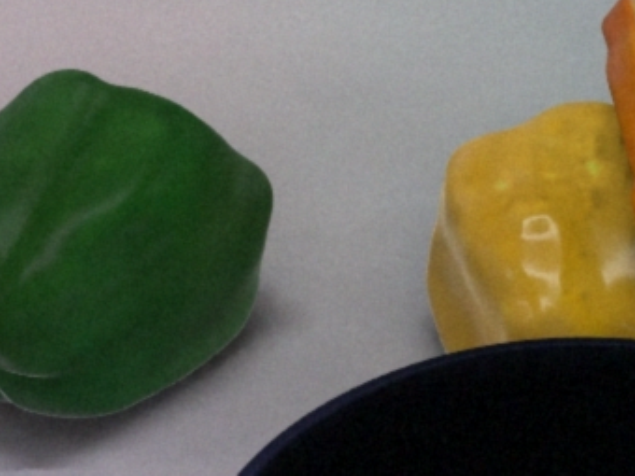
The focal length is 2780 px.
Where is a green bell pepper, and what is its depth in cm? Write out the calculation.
Pixel: (90, 269)
Opposite edges: (124, 86), (124, 408)
Span in the image = 408 - 86 = 322 px
Physical span ≈ 8.8 cm
Depth = focal length * physical span / span in the image = 2780 * 8.8 / 322 = 76.0 cm
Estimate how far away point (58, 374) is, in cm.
72.1
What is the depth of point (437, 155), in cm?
85.2
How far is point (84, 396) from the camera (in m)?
0.729
